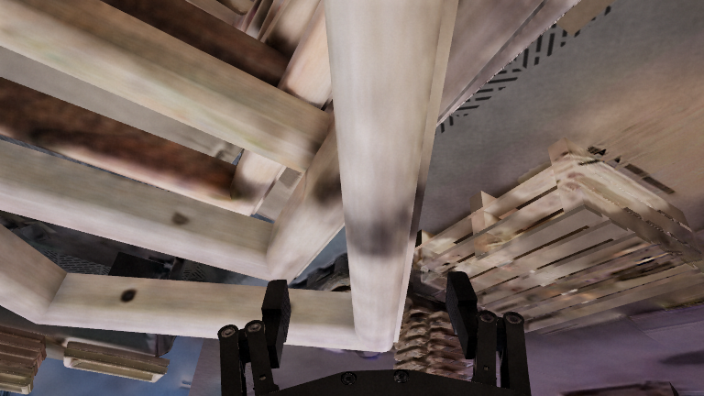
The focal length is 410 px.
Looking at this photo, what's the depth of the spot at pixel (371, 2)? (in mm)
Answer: 93 mm
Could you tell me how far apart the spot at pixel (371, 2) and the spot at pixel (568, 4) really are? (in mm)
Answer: 212 mm
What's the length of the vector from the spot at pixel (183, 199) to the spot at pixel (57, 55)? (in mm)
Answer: 124 mm
